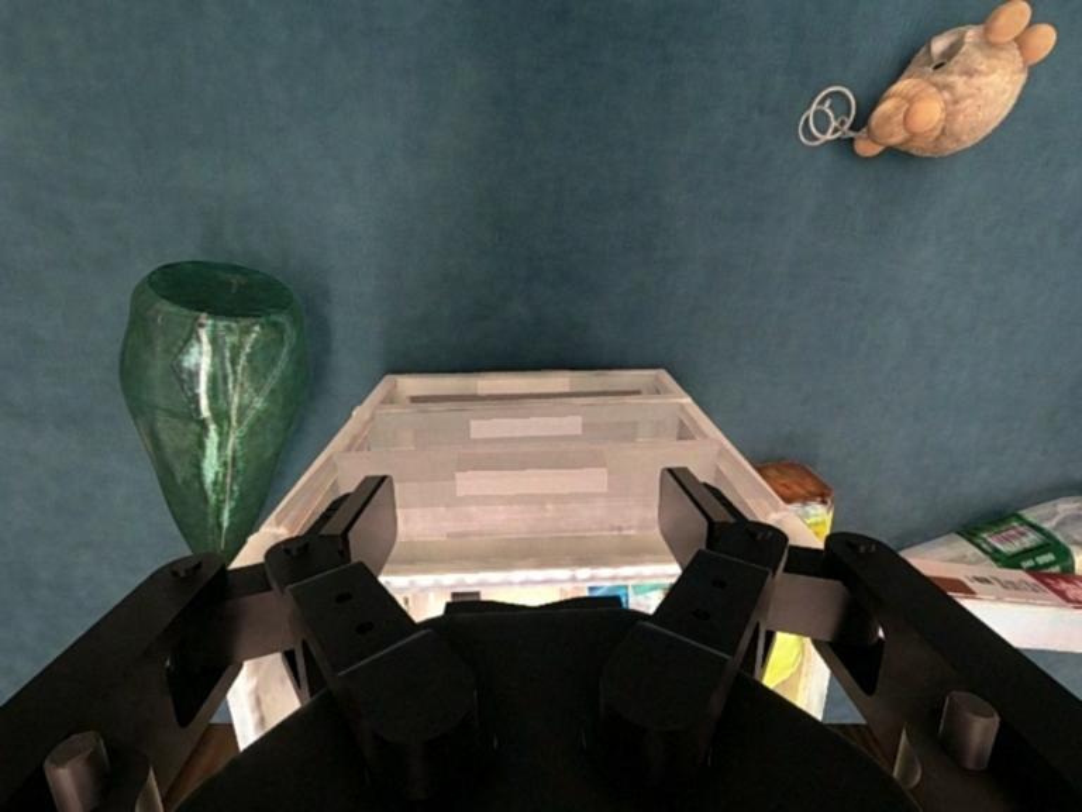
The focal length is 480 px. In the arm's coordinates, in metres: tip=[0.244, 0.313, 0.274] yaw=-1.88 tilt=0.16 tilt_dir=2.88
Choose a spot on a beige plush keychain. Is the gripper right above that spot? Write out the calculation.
Beige plush keychain: pixel (958, 64)
Going straight down, the gripper lands at: (520, 325)
Gap right in the picture: about 0.233 m
Gap up in the picture: about 0.150 m
Picture right, in the arm's axes = (cos(yaw), sin(yaw)) = (cos(-1.88), sin(-1.88)) = (-0.304, -0.953)
Picture up, in the arm's axes = (-sin(yaw), cos(yaw)) = (0.953, -0.304)
Move = gap right * picture right + gap up * picture up = 0.233 * (-0.304, -0.953) + 0.150 * (0.953, -0.304) = (0.072, -0.268) m
Target = tip + move = (0.244, 0.313) + (0.072, -0.268) = (0.316, 0.045) m
Distance to move = sqrt(0.072^2 + (-0.268)^2) = 0.278 m
Lined up (within 0.02 m)? 0.278 >= 0.02, so no
